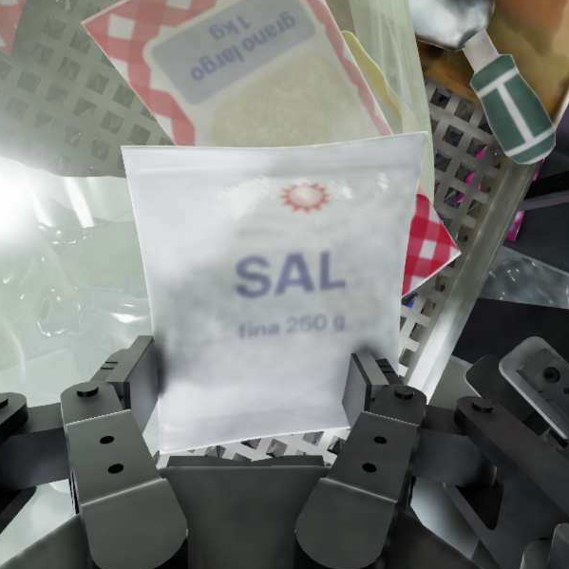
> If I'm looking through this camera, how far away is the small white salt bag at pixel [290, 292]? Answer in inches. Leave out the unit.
5.2
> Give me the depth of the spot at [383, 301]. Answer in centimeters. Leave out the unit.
14.1
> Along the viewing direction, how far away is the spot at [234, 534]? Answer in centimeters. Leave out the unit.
6.7
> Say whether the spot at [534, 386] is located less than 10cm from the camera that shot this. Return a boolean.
False
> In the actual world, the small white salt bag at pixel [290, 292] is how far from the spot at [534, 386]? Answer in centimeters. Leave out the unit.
11.4
